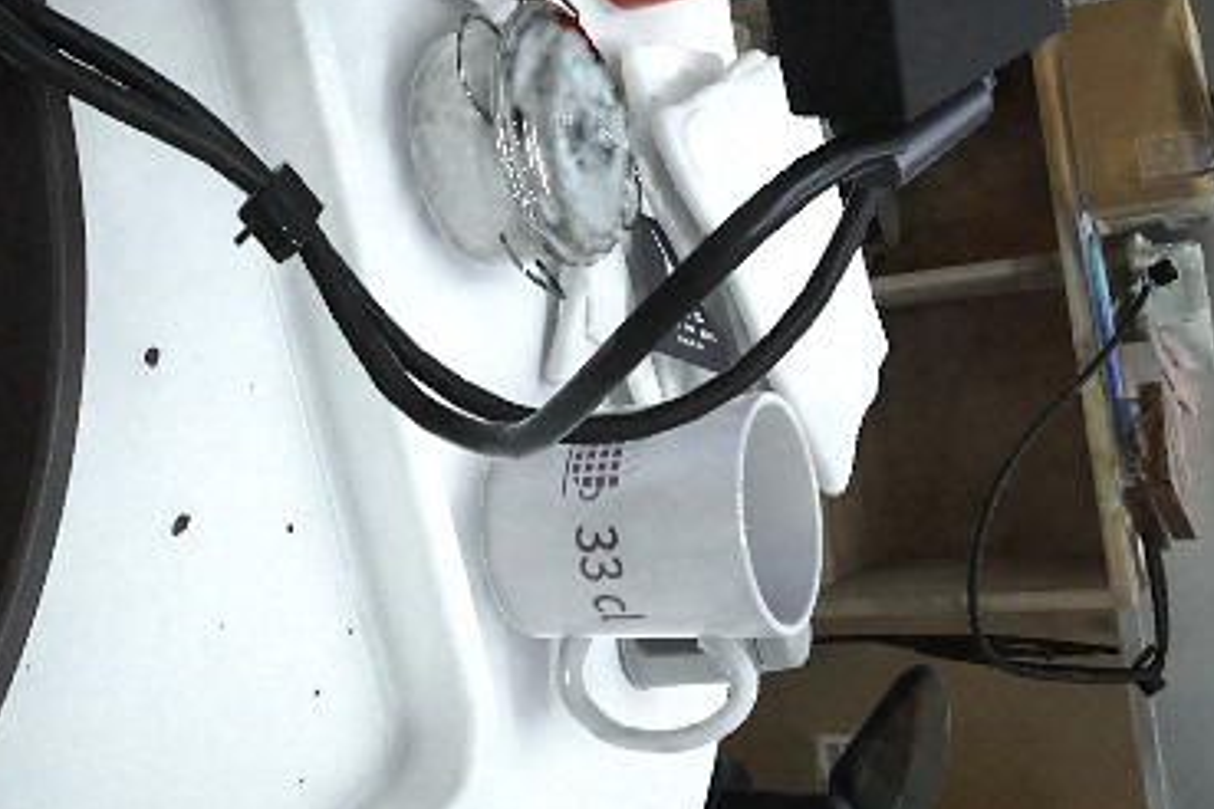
### Check the length of the domed lid at 544,54. I need it in cm. A rough figure will do.
I make the domed lid at 544,54 about 9 centimeters.

### Estimate depth: the folded cloth at 715,156. I need it in cm. A rough figure will do.
Roughly 57 centimeters.

